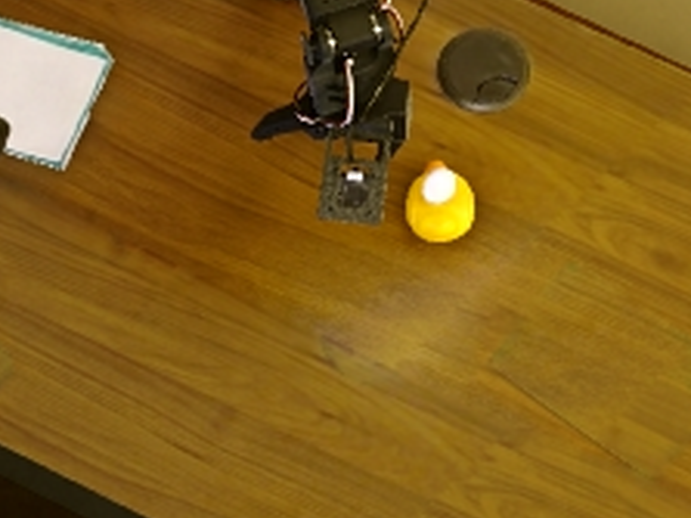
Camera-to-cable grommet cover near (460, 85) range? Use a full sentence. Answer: From where the picture was taken, the cable grommet cover near (460, 85) is about 4.42 meters away.
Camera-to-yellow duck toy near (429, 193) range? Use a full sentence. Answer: From where the picture was taken, the yellow duck toy near (429, 193) is about 4.32 meters away.
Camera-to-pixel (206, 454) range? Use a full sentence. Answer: From where the picture was taken, pixel (206, 454) is about 4.31 meters away.
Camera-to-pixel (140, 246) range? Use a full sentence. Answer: From where the picture was taken, pixel (140, 246) is about 4.37 meters away.
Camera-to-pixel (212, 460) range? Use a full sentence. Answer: From where the picture was taken, pixel (212, 460) is about 4.30 meters away.
